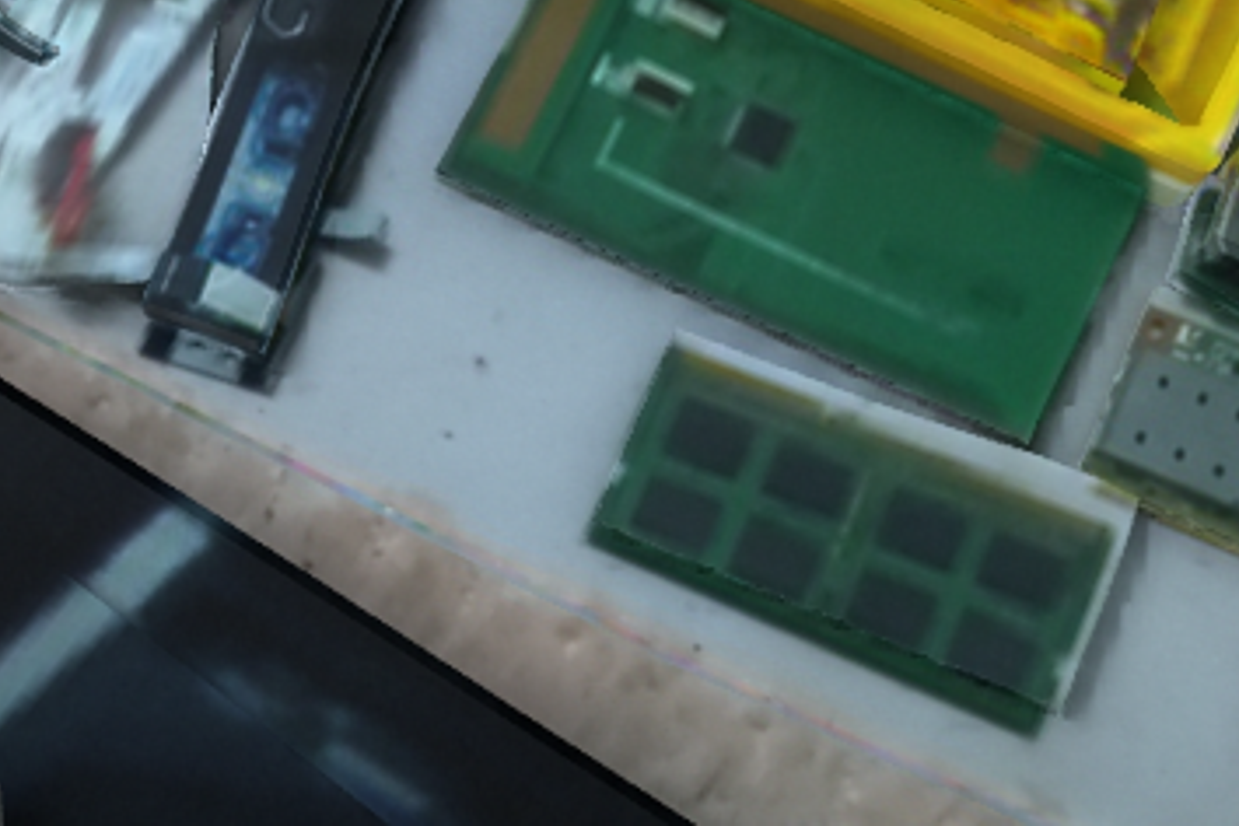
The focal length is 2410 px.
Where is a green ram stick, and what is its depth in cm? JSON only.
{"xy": [764, 488], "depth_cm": 33.7}
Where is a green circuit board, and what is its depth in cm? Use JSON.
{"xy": [754, 162], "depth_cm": 35.1}
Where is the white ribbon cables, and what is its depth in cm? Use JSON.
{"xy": [29, 194], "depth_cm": 34.1}
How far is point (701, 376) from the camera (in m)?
0.34
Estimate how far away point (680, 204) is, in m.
0.35
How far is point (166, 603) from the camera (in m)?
0.31
